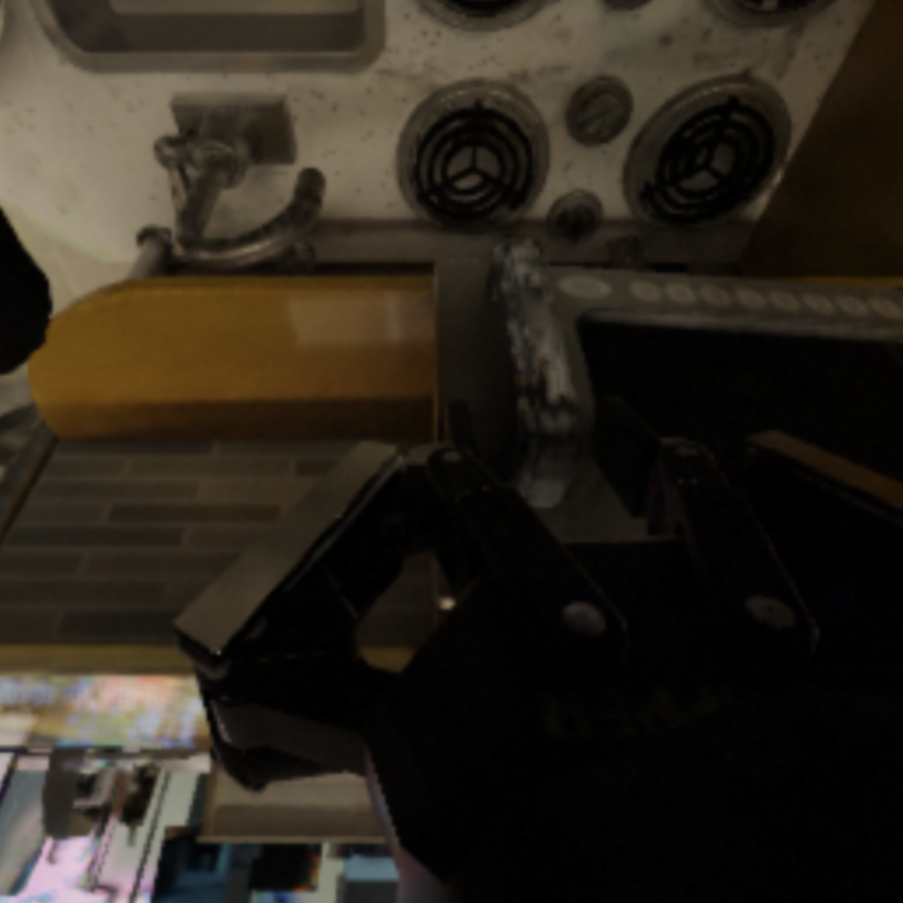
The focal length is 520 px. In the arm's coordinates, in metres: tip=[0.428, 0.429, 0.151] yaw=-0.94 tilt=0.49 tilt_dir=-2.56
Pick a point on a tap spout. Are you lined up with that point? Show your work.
Tap spout: pixel (201, 215)
Where the gripper would land: (509, 284)
Offset right in the image ≈ -0.187 m
Offset up in the image ≈ -0.047 m (as if seen from straight overhead; perspective puts the point's pixel above the landing spot)
Image right, in the arm's axes = (cos(yaw), sin(yaw)) = (cos(-0.94), sin(-0.94)) = (0.590, -0.808)
Image up, in the arm's axes = (-sin(yaw), cos(yaw)) = (0.808, 0.590)
Move = offset right × image right + offset up × image up = -0.187 × (0.590, -0.808) + (-0.047) × (0.808, 0.590) = (-0.148, 0.123) m
New position = tip + move = (0.428, 0.429) + (-0.148, 0.123) = (0.280, 0.552) m
Distance to move = √((-0.148)² + 0.123²) = 0.192 m
Lined up (within 0.02 m)? 0.192 ≥ 0.02, so no
